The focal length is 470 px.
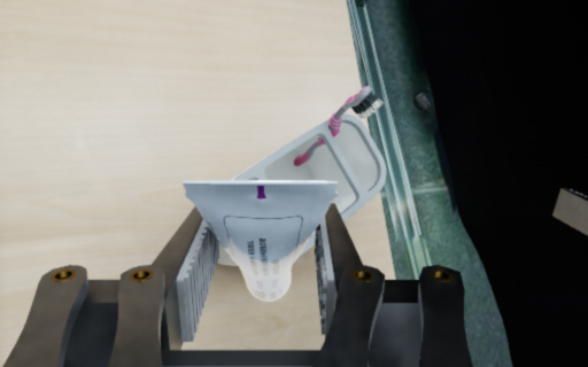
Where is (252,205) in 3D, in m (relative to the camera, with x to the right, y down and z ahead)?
(-0.013, 0.007, 0.140)

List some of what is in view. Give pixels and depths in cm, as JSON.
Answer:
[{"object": "pink toothbrush", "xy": [357, 103], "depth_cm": 34.3}, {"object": "white toothpaste tube", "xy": [263, 215], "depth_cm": 14.3}]

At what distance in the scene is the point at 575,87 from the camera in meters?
1.260

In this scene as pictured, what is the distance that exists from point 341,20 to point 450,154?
3.216ft

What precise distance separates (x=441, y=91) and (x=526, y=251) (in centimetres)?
54.1

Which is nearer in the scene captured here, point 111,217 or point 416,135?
point 111,217

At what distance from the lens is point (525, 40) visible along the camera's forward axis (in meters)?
1.332

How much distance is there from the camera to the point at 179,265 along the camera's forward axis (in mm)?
135

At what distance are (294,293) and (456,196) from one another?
1.084 m

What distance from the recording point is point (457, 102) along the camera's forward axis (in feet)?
4.665

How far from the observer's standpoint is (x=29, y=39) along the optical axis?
402mm

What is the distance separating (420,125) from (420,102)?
0.232 ft

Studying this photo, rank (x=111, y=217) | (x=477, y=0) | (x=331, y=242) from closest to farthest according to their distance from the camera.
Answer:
(x=331, y=242), (x=111, y=217), (x=477, y=0)

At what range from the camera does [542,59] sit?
1.311 metres

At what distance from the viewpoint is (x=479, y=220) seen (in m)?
1.403

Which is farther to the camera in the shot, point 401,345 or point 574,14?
point 574,14

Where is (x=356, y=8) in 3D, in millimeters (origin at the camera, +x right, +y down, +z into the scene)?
(183, -513, 1369)

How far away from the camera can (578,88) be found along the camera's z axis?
1.256 m
